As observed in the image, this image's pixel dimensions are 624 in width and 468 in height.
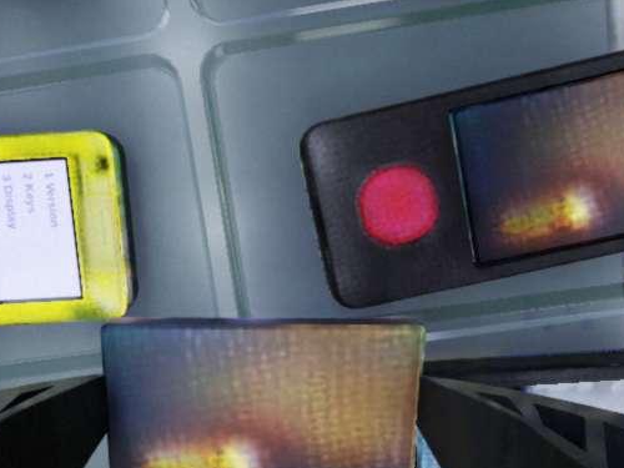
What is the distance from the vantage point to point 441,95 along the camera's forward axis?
14.3cm

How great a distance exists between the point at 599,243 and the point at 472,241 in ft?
0.114

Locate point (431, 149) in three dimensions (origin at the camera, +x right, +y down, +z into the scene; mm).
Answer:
(32, -23, 144)

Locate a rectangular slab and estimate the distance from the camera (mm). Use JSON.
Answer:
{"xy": [184, 376], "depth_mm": 107}

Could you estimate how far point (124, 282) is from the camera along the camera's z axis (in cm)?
14.2

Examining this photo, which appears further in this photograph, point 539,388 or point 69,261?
point 539,388

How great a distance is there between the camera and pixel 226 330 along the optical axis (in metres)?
0.106

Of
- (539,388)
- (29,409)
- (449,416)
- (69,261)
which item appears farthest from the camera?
(539,388)

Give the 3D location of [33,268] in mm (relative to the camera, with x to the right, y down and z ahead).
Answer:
(-80, 10, 139)

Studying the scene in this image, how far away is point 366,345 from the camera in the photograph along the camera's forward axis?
110 millimetres

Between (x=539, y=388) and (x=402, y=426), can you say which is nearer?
(x=402, y=426)

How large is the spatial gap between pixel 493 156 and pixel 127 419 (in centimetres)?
11.5

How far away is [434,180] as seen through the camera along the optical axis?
14.5cm

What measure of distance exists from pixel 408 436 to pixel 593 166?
0.293 feet

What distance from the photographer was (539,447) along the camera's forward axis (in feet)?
0.238

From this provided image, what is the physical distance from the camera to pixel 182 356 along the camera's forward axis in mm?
106

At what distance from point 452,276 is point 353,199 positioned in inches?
1.40

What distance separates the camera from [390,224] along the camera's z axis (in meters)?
0.146
